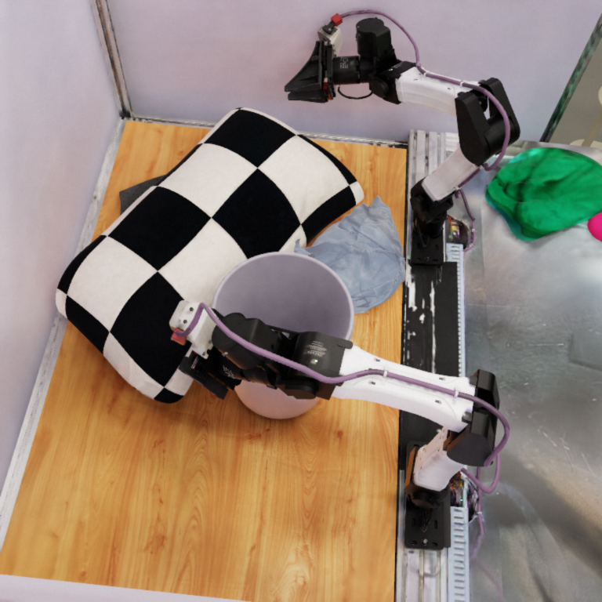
Q: Estimate the extra distance from the camera to pixel (389, 197) compared with pixel (270, 210). (Unit: m)
A: ~0.27m
Q: Estimate the extra distance from the camera to the green garment at (556, 185) compared with pixel (385, 96). (Unit: m)
A: ~0.25m
Q: Estimate the extra distance from the camera to pixel (467, 254) compared with pixel (76, 457). (Unit: m)
A: ~0.26m
Q: Estimate the extra distance from the camera to pixel (567, 168) compared with pixel (275, 261). (Unit: m)
A: ~0.42m
Q: Any idea how far pixel (275, 261) is from the green garment at (556, 185), in m?
A: ~0.78m
